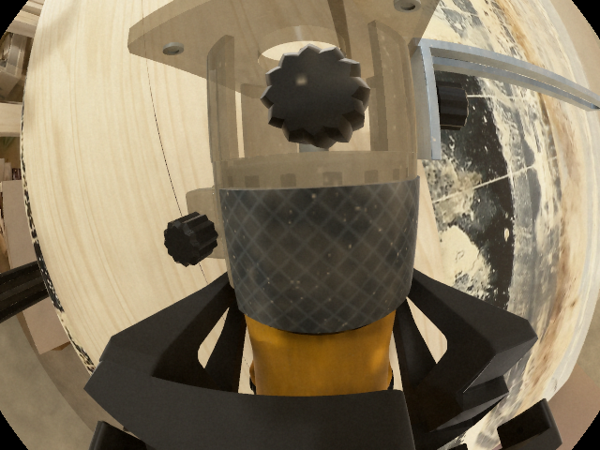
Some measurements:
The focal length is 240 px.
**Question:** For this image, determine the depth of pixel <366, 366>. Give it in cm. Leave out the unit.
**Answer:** 8

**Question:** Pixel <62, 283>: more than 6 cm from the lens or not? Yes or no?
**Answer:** yes

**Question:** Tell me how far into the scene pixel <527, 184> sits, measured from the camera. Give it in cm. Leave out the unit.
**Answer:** 20

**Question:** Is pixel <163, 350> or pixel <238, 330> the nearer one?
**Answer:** pixel <163, 350>

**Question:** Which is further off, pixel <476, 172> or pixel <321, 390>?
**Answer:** pixel <476, 172>

